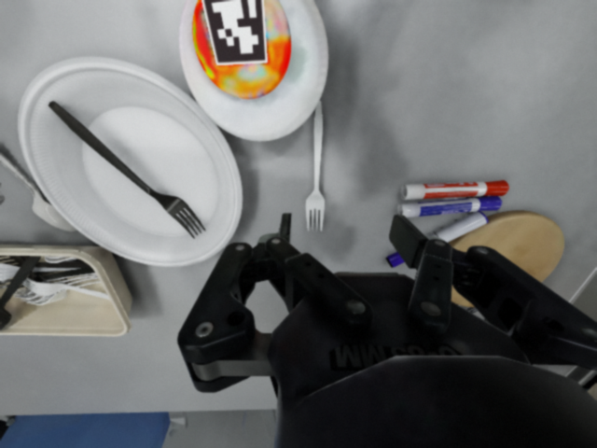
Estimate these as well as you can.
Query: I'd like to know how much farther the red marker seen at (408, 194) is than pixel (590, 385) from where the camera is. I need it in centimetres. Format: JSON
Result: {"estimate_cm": 17.7}
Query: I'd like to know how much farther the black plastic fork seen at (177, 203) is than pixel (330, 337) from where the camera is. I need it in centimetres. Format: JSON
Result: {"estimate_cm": 19.9}
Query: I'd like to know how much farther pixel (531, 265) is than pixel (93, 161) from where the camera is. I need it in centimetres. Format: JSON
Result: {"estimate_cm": 5.7}
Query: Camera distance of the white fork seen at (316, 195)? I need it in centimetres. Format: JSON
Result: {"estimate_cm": 25.7}
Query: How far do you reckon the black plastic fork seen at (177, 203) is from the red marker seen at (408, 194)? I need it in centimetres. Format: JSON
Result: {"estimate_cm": 27.8}
